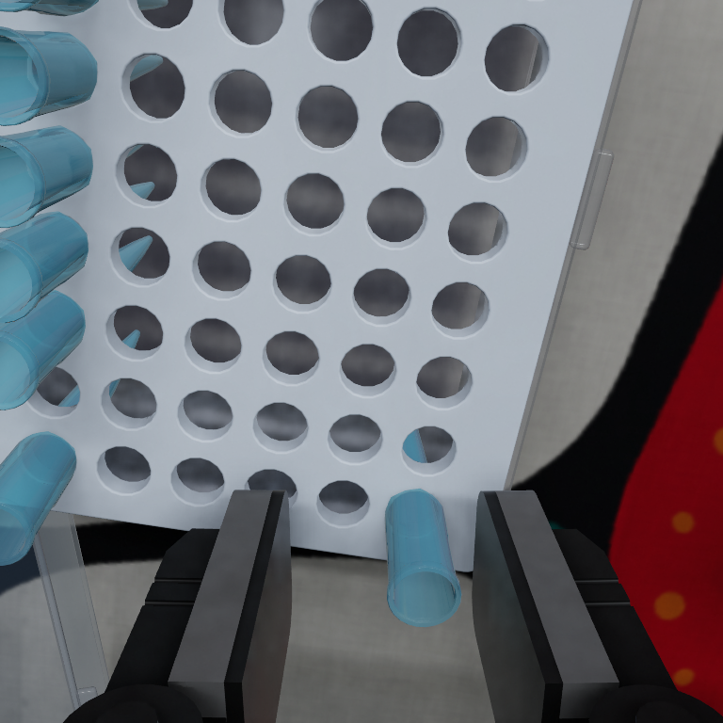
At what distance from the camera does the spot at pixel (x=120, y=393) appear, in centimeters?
16.3 centimeters
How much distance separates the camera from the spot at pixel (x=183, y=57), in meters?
0.096 meters
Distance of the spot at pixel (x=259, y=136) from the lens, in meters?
0.099 meters
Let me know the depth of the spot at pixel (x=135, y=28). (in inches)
3.7 inches
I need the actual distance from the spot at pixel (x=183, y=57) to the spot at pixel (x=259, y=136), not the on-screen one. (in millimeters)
12 millimeters
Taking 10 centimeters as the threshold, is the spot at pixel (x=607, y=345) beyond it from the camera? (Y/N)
Y
